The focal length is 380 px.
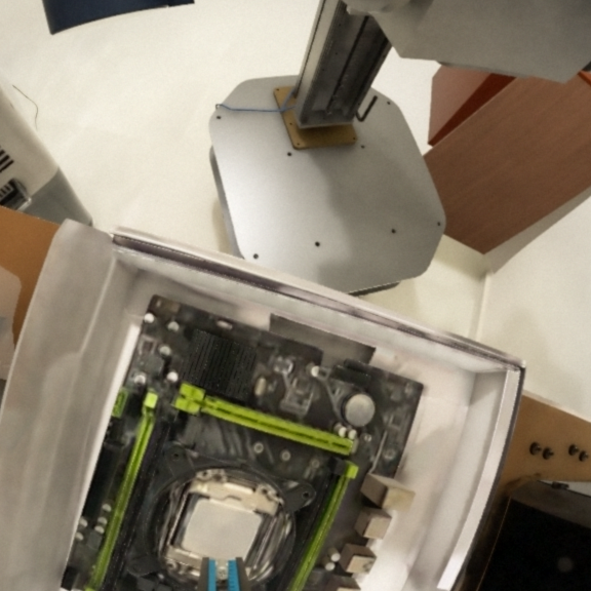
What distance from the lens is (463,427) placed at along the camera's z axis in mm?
250

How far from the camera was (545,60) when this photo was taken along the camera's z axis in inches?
13.19

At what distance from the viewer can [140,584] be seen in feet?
0.57

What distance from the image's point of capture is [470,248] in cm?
142.0

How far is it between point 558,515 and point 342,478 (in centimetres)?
16.4

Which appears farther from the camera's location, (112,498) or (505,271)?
(505,271)

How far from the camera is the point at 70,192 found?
0.86 metres

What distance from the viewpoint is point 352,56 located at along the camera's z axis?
635mm

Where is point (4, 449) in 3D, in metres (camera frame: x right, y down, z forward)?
(-0.120, 0.066, 0.119)

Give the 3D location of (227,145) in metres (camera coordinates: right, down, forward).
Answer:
(-0.147, -0.351, 0.840)

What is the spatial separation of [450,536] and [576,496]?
0.388 ft

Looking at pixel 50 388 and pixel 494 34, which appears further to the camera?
pixel 494 34

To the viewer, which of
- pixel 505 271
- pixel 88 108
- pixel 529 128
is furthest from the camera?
pixel 505 271

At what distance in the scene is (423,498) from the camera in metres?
0.23

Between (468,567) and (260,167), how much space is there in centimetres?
82.1

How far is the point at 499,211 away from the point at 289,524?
137.2 cm

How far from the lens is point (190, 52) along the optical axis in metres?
1.34
